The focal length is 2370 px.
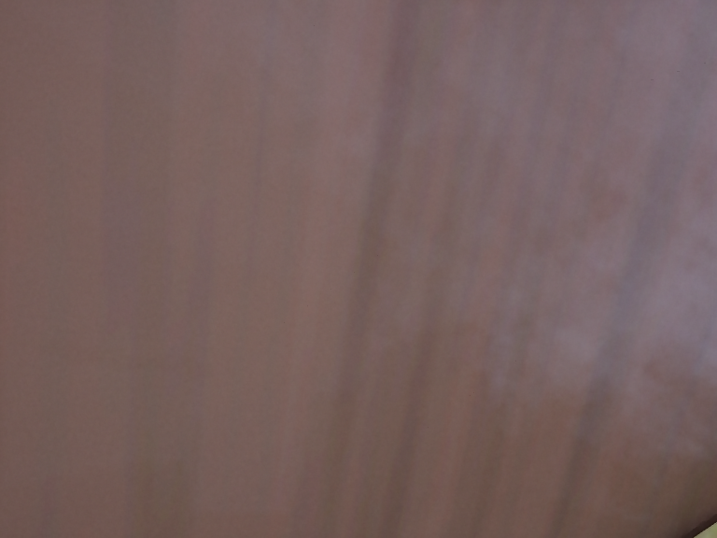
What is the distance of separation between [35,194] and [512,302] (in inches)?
5.55

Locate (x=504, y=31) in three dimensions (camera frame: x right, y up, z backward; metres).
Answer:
(0.024, 0.038, -0.382)

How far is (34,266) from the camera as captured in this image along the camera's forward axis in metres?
0.339

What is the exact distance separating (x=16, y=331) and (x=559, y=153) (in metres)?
0.118

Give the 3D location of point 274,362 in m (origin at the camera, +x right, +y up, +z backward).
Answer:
(-0.014, -0.016, -0.402)

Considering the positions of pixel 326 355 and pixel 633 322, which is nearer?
pixel 326 355

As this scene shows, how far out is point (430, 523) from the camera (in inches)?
19.22

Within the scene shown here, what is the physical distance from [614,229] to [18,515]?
13.7cm

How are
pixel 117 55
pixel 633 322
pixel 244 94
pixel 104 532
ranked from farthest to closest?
pixel 633 322 → pixel 104 532 → pixel 244 94 → pixel 117 55

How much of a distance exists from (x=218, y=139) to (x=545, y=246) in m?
0.109

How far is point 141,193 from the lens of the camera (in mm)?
345

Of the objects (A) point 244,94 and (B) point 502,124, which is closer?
(A) point 244,94

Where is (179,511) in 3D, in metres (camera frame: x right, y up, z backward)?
(-0.031, -0.042, -0.414)

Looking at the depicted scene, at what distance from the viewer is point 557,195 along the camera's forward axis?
43.2 centimetres

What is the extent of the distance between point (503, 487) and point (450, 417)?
4.5 cm

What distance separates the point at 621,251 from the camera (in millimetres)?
465

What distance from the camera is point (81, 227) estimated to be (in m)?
0.340

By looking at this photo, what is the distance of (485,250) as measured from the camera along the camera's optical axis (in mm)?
427

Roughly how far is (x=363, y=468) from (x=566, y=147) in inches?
2.97

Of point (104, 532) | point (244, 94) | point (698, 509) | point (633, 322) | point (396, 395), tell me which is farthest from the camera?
point (698, 509)

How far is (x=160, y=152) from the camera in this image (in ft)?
1.119

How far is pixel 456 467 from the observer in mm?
479

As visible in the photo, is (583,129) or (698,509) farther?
(698,509)
